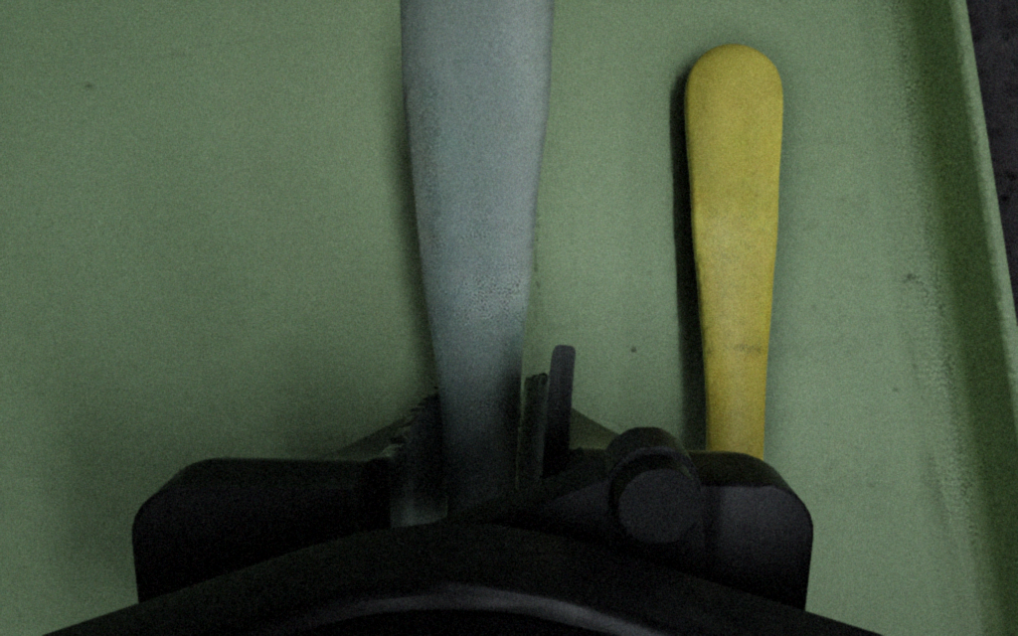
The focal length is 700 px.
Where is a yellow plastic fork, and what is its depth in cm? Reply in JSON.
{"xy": [729, 121], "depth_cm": 16.3}
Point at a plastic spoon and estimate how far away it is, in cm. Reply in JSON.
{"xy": [469, 93], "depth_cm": 10.3}
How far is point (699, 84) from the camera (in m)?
0.166
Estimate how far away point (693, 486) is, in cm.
5.2
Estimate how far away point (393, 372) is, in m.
0.174
